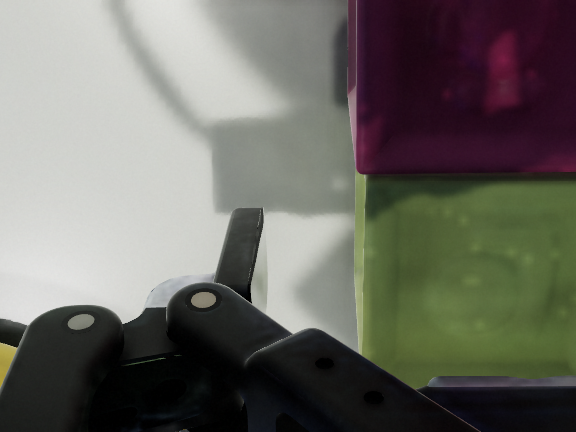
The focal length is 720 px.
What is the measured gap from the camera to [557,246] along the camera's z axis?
0.148 meters

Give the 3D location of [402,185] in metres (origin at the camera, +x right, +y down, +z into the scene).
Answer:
(0.023, -0.006, 0.141)

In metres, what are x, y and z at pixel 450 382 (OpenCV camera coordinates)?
(0.023, 0.024, 0.101)

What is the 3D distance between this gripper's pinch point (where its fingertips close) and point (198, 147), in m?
0.069

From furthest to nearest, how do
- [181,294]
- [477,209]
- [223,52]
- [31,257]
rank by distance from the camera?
[31,257]
[223,52]
[477,209]
[181,294]

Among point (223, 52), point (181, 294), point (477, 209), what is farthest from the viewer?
point (223, 52)

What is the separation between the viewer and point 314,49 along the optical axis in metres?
0.184

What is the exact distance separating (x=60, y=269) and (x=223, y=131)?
67 mm

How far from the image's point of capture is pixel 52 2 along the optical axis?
0.182 metres

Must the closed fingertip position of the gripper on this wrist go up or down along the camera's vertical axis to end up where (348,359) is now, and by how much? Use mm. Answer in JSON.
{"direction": "down", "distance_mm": 18}

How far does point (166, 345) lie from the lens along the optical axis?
0.377ft

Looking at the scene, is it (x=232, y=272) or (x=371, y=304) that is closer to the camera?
(x=232, y=272)

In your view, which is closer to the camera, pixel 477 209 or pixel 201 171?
pixel 477 209

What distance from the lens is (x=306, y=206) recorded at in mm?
203

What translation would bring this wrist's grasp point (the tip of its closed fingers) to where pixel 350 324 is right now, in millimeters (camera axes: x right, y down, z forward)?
(-18, 32, 47)

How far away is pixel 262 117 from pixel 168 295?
76mm

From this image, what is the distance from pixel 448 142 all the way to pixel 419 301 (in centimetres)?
3.7

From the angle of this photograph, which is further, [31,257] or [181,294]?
[31,257]

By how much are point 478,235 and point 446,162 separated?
1.9 centimetres

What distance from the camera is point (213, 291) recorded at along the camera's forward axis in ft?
0.389

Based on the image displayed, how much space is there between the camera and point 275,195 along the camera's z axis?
0.202 metres

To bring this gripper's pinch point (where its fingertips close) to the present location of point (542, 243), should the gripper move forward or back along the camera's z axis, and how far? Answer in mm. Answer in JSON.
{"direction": "back", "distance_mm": 26}

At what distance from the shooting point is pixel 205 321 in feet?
0.366

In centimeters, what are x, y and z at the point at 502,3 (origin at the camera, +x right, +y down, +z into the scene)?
(3.8, -3.8, 12.6)

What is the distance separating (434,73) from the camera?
13.4 cm

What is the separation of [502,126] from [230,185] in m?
0.086
